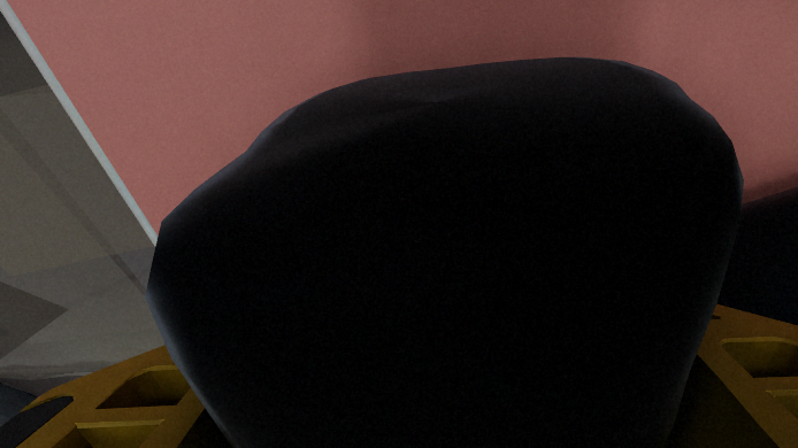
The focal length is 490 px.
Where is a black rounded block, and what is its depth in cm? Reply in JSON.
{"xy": [398, 284], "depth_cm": 3.9}
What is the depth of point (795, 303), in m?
0.103
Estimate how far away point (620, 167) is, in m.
0.043
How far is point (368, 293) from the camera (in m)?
0.039
